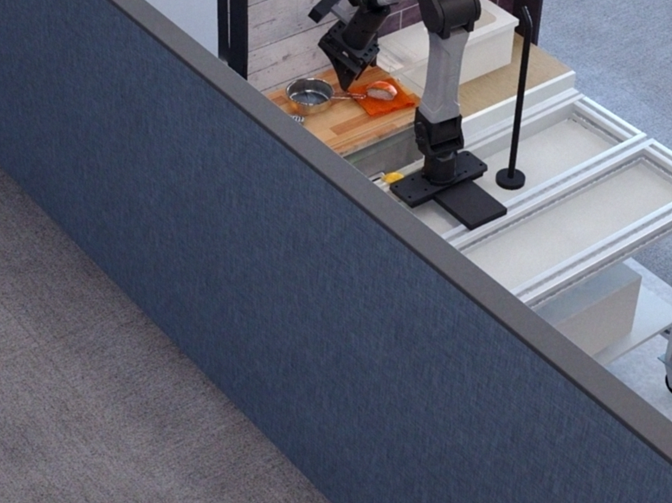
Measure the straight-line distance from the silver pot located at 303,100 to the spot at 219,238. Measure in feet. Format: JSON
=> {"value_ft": 1.2}
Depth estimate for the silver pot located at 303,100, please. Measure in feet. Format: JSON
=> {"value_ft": 11.0}
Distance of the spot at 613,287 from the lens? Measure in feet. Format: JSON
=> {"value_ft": 10.7}
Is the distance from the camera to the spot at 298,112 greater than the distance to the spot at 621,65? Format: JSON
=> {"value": false}
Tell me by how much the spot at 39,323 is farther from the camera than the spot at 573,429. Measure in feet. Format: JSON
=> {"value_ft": 3.9}
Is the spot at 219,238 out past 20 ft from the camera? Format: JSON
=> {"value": false}
